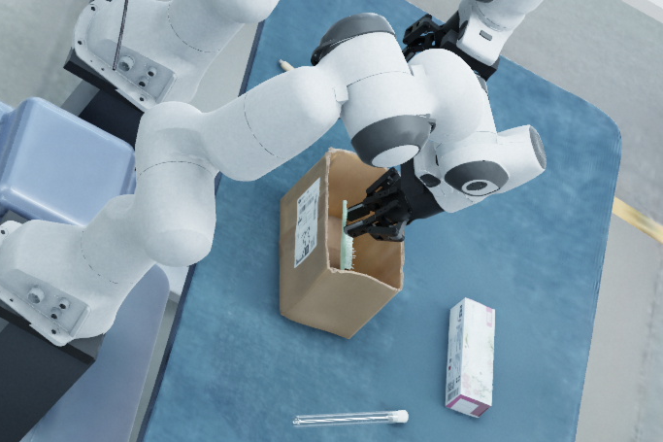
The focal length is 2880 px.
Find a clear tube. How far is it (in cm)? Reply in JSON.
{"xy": [366, 418], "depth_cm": 448.7}
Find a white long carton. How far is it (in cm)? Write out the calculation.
Pixel: (461, 357)
Endpoints: (447, 356), (493, 358)
Span in the image = √((493 - 447)² + (358 - 356)²) = 46 px
True span ≈ 7.4 cm
Depth = focal length × true span / span in the image = 2880 × 7.4 / 46 = 463.3 cm
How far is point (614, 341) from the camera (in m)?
5.99
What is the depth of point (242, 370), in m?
4.43
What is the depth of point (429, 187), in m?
4.39
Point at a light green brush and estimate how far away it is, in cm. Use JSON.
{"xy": [348, 239], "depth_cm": 455.2}
